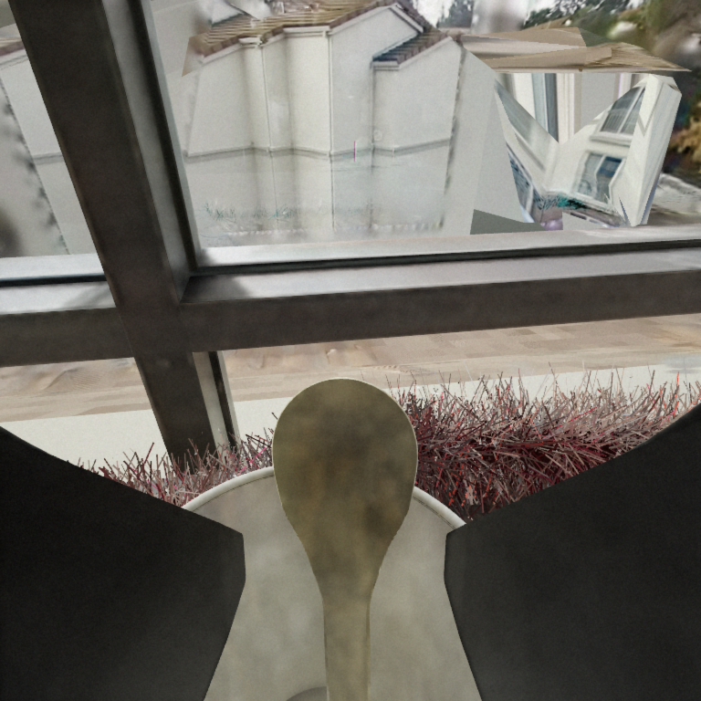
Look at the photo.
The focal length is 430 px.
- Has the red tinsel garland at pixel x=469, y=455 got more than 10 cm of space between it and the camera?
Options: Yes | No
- Yes
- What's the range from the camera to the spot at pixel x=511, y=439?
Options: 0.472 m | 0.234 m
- 0.234 m
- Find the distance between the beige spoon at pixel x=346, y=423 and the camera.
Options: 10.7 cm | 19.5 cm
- 10.7 cm
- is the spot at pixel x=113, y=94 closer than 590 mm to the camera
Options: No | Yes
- Yes
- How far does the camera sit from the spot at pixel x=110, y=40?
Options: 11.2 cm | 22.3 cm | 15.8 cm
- 22.3 cm
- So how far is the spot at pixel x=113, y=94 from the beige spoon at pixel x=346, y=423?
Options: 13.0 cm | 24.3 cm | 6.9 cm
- 24.3 cm
